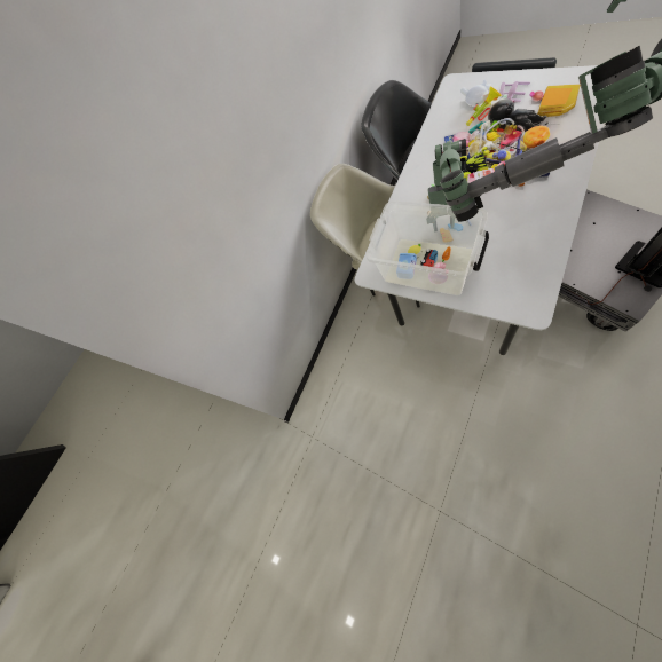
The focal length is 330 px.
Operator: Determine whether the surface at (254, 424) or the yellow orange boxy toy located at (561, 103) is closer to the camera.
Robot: the yellow orange boxy toy located at (561, 103)
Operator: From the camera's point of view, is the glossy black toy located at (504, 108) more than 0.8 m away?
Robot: yes
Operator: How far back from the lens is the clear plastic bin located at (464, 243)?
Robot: 1.4 m
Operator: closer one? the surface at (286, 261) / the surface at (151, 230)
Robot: the surface at (151, 230)
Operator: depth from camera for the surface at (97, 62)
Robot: 0.8 m
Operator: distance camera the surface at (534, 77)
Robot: 1.6 m
